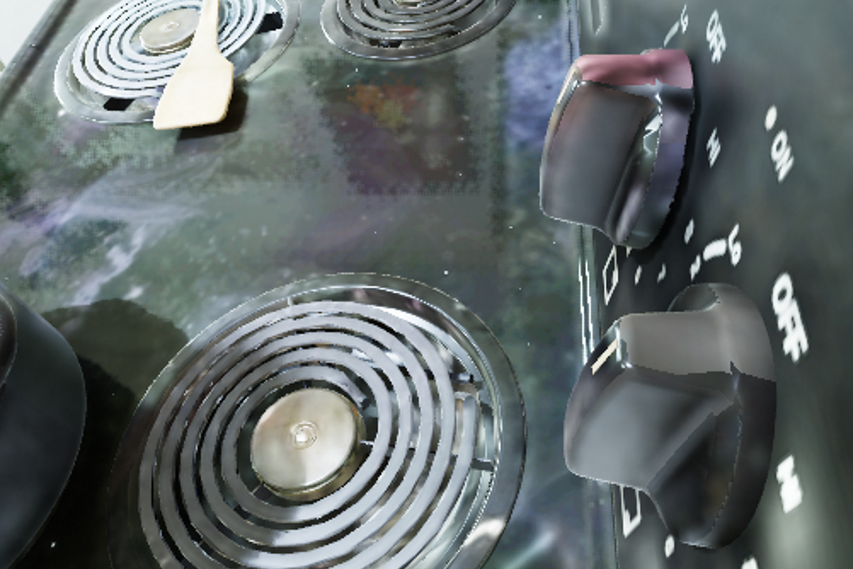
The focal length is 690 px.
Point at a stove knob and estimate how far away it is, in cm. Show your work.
Pixel: (693, 385)
Opposite edges: (597, 343), (771, 454)
Size in the image = sqrt((771 - 597)^2 + (454 - 343)^2) = 206 px
Actual size: about 3.3 cm
Depth = focal length * actual size / size in the image = 690 * 3.3 / 206 = 11.1 cm
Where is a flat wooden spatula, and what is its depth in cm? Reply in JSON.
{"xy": [210, 101], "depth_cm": 57.1}
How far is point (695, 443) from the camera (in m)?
0.120
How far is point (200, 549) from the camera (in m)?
0.356
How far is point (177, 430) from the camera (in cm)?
40.0
